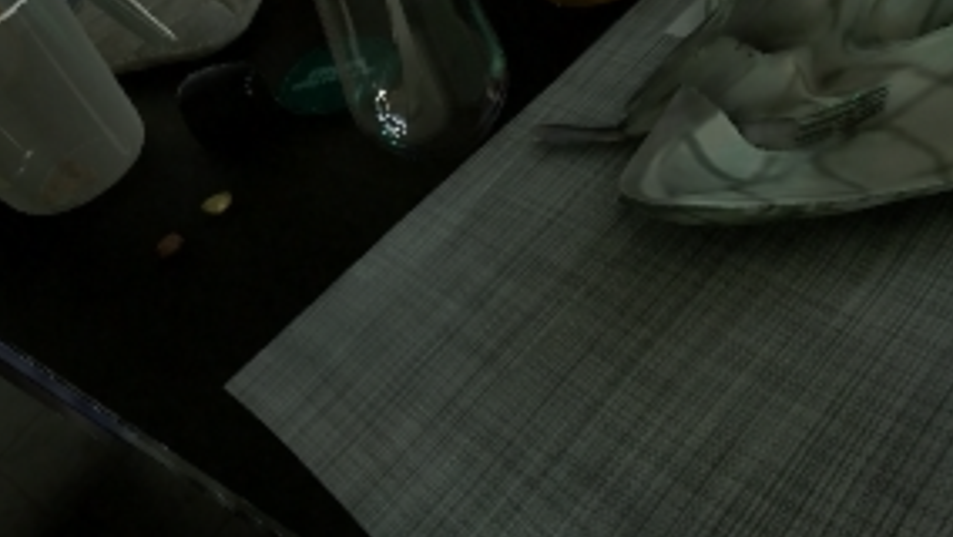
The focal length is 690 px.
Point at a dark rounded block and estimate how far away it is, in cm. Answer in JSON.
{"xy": [236, 102], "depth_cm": 43.6}
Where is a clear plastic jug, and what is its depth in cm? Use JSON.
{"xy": [21, 68], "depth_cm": 39.5}
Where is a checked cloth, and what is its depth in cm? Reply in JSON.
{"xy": [857, 21], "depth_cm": 33.6}
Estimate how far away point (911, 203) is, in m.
0.303
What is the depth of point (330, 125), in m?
0.454
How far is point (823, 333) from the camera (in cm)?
27.8
